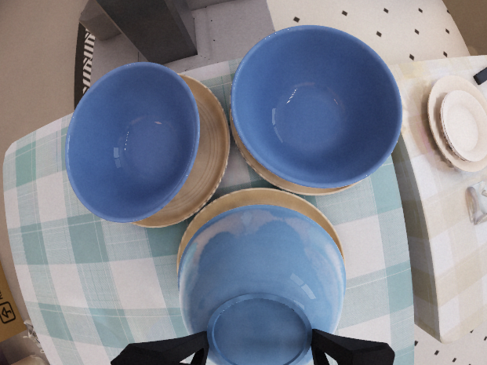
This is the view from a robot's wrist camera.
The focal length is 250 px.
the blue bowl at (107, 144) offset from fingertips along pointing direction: 120 mm.
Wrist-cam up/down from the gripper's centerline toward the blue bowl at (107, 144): Up.
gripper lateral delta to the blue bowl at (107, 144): Left: 200 mm.
